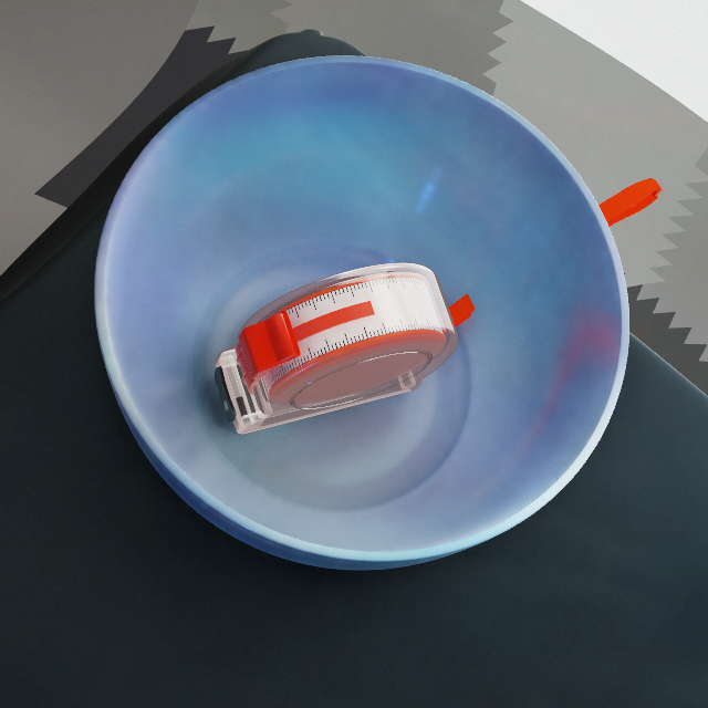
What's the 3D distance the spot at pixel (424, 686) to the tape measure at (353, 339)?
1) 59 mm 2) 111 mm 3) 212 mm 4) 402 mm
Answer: 2
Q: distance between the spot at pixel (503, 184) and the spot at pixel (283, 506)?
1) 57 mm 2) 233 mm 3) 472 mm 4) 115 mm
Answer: 4
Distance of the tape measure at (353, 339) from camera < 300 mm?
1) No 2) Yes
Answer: 1
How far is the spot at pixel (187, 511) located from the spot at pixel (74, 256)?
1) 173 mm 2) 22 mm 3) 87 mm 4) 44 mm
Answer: 3
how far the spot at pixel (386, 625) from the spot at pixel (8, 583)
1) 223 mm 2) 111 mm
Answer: 2
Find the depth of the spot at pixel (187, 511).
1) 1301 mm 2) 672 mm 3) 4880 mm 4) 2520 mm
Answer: 2
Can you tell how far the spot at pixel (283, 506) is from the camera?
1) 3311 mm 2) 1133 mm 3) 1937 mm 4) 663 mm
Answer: 4
